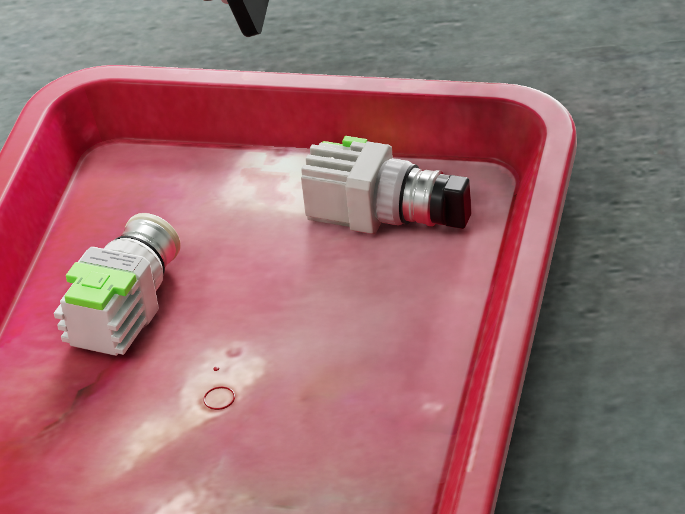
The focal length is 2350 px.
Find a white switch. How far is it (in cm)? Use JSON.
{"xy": [344, 179], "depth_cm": 101.0}
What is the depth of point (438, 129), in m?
1.057
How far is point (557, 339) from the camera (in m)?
0.968
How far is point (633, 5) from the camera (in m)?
1.143
